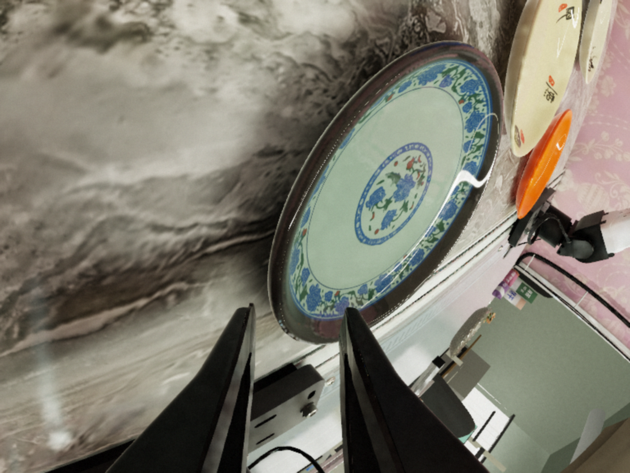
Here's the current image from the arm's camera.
how much left or right till im lined up with the point at (x=531, y=76)
Answer: right by 166 mm
Which is closer to the hand's fingertips, the orange plate at (x=537, y=177) or the patterned plate at (x=404, y=197)?
Answer: the patterned plate
What direction, left or right, puts the gripper in line with the point at (x=158, y=103)?
Answer: left
How far forward must the end effector still travel before its fingertips come level with the point at (x=531, y=76)?
Answer: approximately 145 mm
Is the point at (x=484, y=166) inside 300 mm of the manipulator's finger tips? (yes/no)
Answer: yes
Give the along-axis distance from the fingertip plane to the point at (x=158, y=103).
Answer: approximately 8 mm
